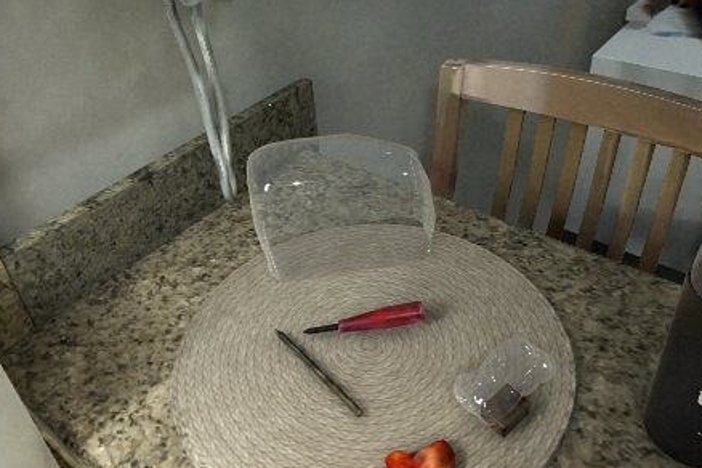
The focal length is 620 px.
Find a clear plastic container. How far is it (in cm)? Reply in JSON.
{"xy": [337, 220], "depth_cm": 65.4}
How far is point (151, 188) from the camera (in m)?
0.728
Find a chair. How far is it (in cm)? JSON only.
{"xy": [600, 93], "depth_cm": 84.7}
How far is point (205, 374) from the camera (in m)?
0.594
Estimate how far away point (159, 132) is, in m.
0.737
